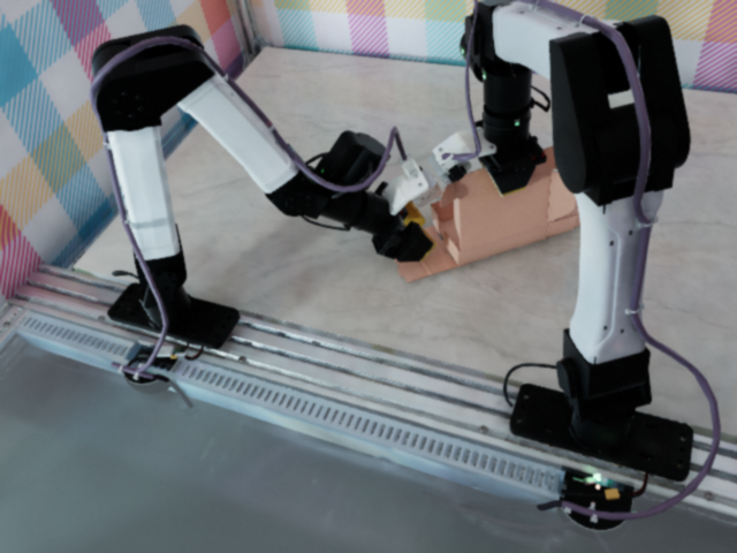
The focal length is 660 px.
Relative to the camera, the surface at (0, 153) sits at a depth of 1021 millimetres.
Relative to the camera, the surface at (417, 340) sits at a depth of 930 millimetres.
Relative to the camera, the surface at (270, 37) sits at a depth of 1544 millimetres.
